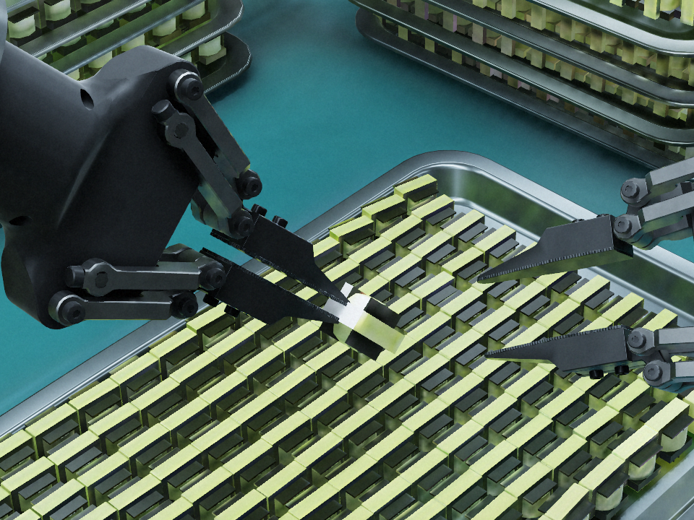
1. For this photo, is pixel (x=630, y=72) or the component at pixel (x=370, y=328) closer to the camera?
The component at pixel (x=370, y=328)
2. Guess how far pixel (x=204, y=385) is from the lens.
Approximately 84 cm
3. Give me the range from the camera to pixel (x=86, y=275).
Approximately 54 cm
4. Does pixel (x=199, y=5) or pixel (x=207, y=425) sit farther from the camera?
Pixel (x=199, y=5)
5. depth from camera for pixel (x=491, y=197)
Approximately 98 cm
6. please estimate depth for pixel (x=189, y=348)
Approximately 86 cm
